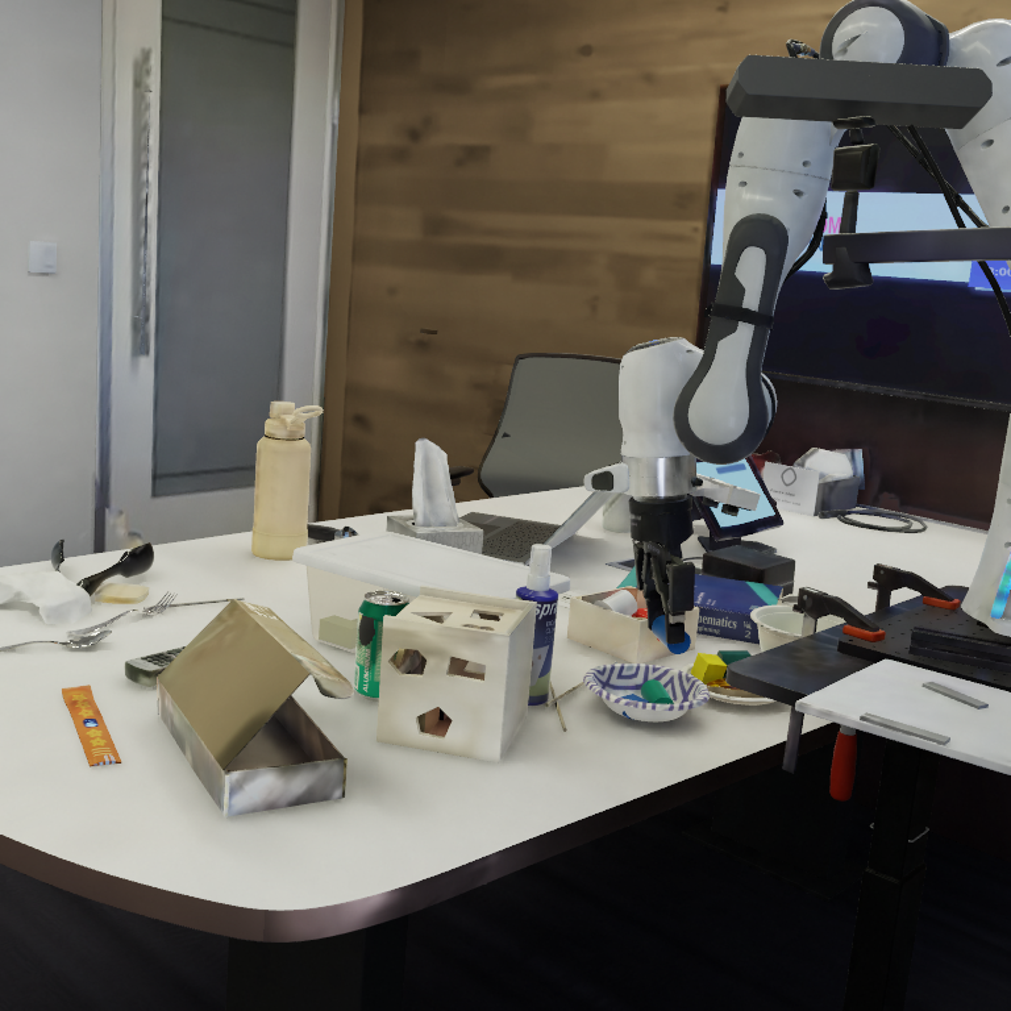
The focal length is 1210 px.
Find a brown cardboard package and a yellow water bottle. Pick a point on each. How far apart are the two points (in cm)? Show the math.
Brown cardboard package: at (206, 697), depth ≈ 121.6 cm
Yellow water bottle: at (282, 437), depth ≈ 198.8 cm
Gap across the image ≈ 31.2 cm
Depth gap = 198.8 − 121.6 = 77.2 cm
Straight-line distance = √(gap across the image² + depth gap²) = √(31.2² + 77.2²) = 83.3 cm
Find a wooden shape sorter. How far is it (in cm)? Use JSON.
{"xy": [494, 698], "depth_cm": 126.5}
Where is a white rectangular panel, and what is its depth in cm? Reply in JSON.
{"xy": [922, 714], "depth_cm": 107.5}
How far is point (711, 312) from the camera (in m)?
1.267
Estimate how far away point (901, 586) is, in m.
1.473
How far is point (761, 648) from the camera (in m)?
1.703
